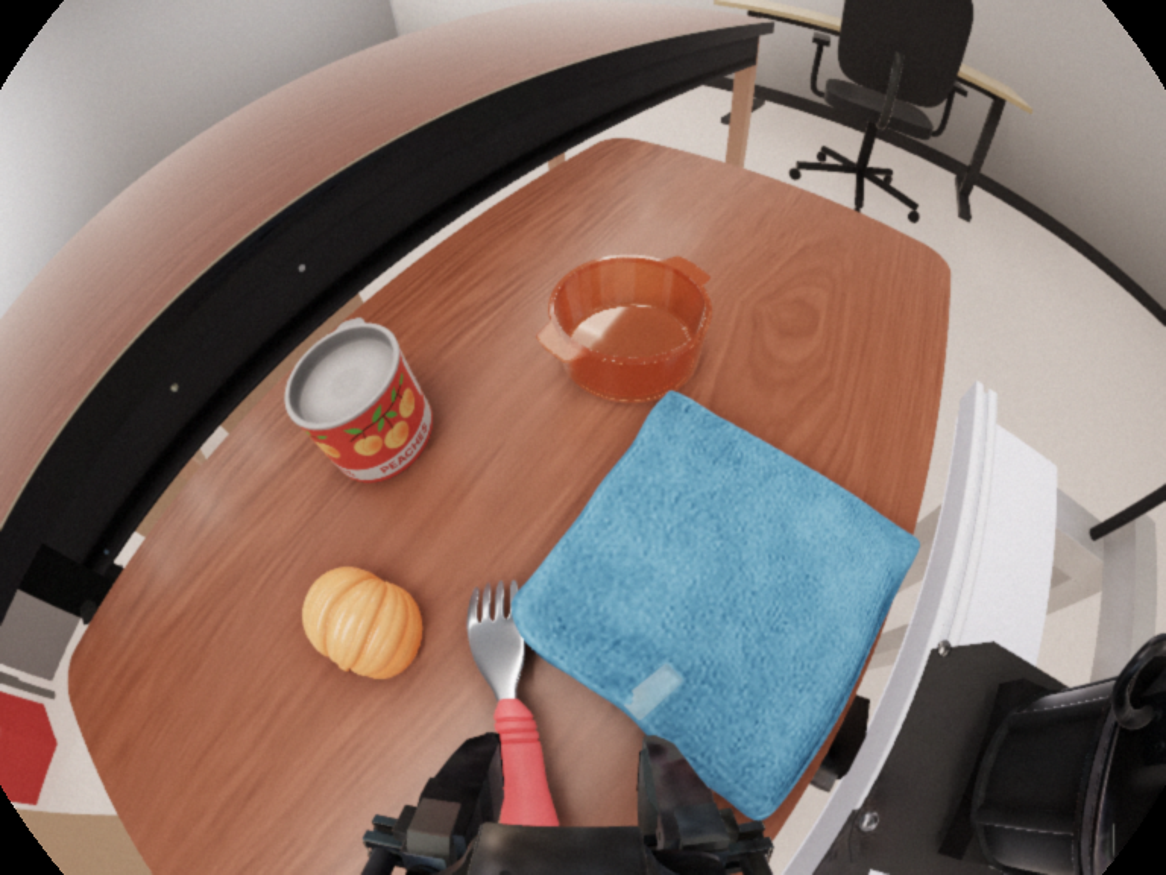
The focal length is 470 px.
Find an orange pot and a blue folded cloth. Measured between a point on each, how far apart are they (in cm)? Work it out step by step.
Orange pot: pixel (655, 351), depth ≈ 26.7 cm
Blue folded cloth: pixel (702, 597), depth ≈ 18.2 cm
Gap in the image plane ≈ 11.6 cm
Depth gap = 26.7 − 18.2 = 8.5 cm
Total distance = √(gap in the image plane² + depth gap²) = √(11.6² + 8.5²) = 14.4 cm
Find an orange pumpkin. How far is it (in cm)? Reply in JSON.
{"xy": [339, 619], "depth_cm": 16.5}
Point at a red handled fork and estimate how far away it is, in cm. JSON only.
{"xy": [527, 799], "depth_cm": 14.0}
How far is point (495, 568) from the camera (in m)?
0.21
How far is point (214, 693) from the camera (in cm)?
16.9
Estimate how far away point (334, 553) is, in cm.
21.3
